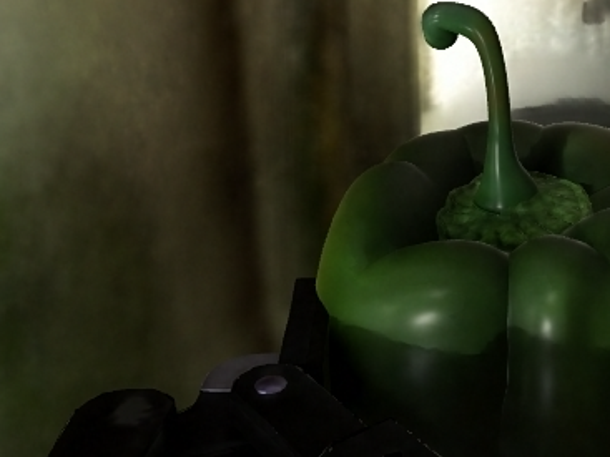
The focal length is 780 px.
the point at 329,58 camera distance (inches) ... 8.3
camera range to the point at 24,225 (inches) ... 5.6
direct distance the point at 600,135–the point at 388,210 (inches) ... 2.0
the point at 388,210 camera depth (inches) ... 5.5
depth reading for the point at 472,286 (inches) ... 4.7
